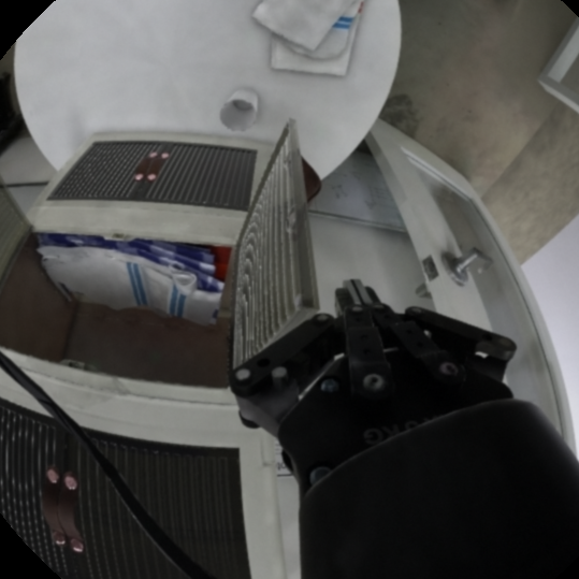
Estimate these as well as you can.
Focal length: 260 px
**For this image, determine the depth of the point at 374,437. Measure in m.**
approximately 0.062 metres

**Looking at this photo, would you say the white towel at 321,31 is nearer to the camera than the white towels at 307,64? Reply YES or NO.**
YES

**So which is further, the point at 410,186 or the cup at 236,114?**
the point at 410,186

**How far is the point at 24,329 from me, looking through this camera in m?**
approximately 0.307 metres

